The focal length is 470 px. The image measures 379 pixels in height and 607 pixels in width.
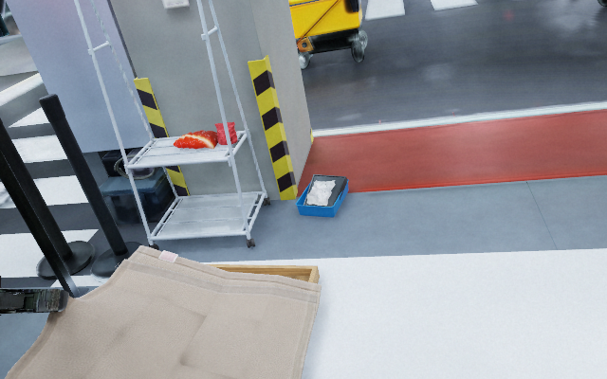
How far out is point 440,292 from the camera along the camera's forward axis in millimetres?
757

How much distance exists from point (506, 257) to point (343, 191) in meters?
1.75

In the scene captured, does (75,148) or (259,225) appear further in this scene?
(259,225)

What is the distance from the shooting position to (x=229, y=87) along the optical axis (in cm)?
237.2

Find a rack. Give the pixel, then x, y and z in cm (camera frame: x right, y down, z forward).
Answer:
[197, 208], at (-58.2, 10.7, 258.8)

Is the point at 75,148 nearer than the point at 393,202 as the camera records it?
Yes

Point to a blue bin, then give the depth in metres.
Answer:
[320, 211], 2.431 metres

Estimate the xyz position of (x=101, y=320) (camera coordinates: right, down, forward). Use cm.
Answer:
(-27.0, 17.6, 63.0)

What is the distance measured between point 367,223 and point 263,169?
2.164 feet

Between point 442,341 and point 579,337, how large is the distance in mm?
181

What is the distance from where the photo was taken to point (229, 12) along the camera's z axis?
7.142ft

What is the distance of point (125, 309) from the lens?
67.5 centimetres

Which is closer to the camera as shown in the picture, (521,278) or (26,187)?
(521,278)

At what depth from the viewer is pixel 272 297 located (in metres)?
0.75

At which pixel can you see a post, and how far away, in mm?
(108, 225), 2306 mm

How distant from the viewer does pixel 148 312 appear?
2.253ft

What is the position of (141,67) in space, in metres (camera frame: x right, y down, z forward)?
(-0.821, -0.618, 2.388)

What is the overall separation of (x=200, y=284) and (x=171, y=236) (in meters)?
1.68

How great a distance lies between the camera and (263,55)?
7.461 ft

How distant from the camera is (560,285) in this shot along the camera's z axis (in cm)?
72.7
